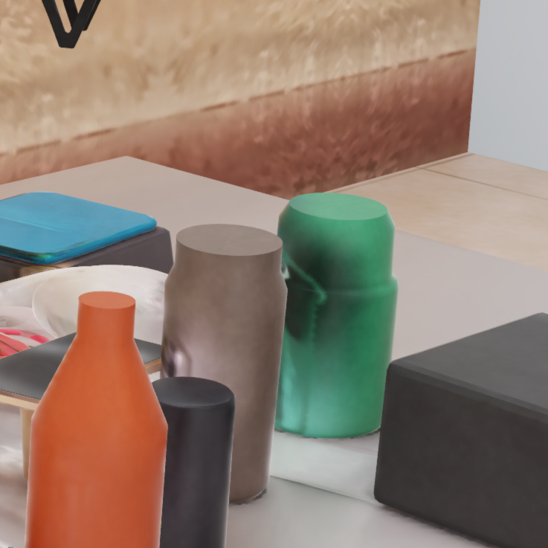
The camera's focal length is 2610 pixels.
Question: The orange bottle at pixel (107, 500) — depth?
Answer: 155 cm

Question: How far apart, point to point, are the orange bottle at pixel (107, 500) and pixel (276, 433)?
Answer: 48 cm

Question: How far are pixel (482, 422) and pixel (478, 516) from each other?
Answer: 7 cm

